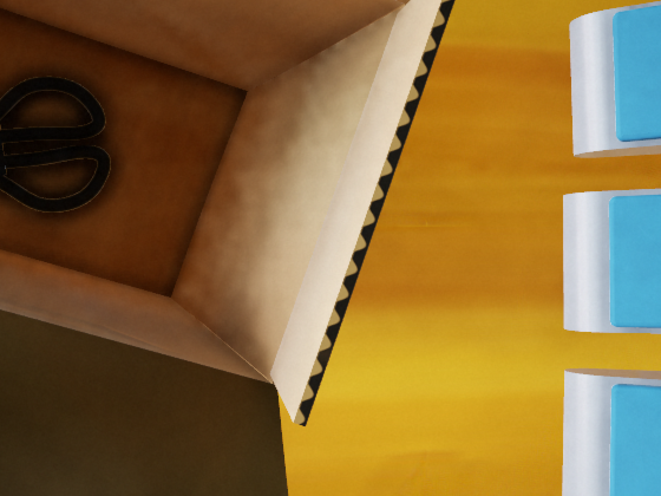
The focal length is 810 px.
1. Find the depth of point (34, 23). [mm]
412 mm.
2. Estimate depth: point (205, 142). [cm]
44.5 cm.
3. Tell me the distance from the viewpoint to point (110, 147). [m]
0.429 m.
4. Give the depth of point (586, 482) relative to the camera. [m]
0.144 m.
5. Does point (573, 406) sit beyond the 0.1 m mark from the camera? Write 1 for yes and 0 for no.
1
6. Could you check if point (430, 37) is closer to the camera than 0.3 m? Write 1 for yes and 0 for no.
1
